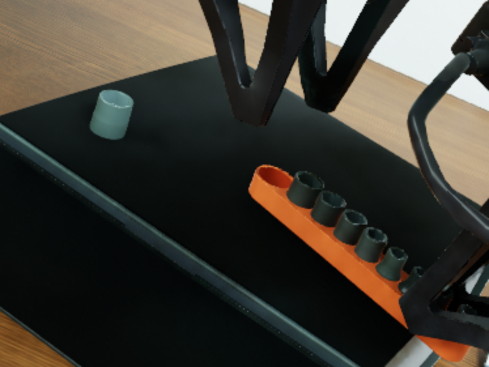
How wide should I open the fingers to get around the largest socket at (115, 115)? Spell it out. -> fifteen millimetres
Find the distance between the socket at (302, 191) and the camera. Spell it out. -> four hundred three millimetres
Give me a length estimate for the largest socket at (115, 115). Spell it out. -> twenty-three millimetres
camera to the largest socket at (115, 115) distance pls
Spell it out. -> four hundred twenty-six millimetres
